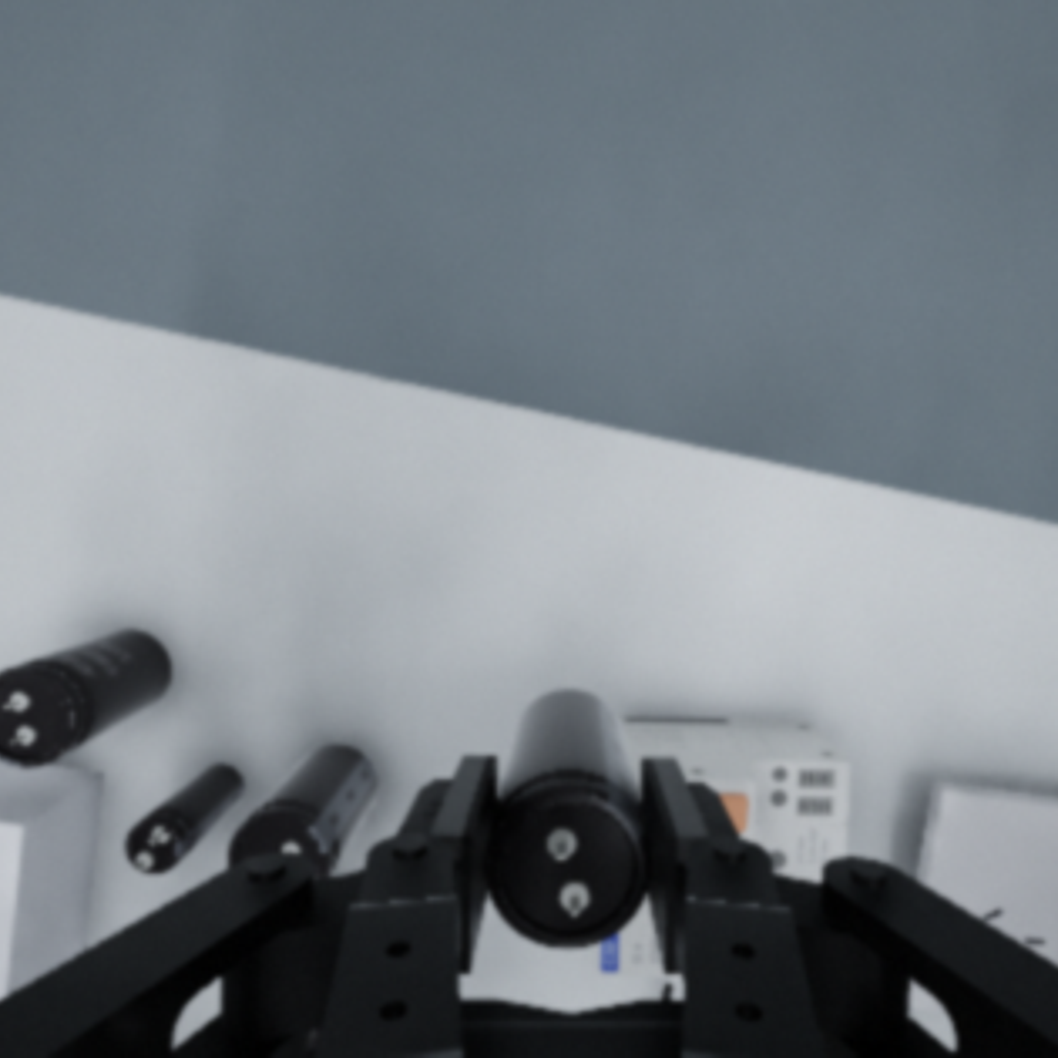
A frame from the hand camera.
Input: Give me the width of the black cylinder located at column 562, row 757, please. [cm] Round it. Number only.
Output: 3
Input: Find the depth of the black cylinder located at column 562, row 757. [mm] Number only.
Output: 143
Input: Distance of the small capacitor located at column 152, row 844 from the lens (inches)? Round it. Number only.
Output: 9
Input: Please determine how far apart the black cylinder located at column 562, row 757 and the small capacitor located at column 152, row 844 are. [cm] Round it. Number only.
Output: 15
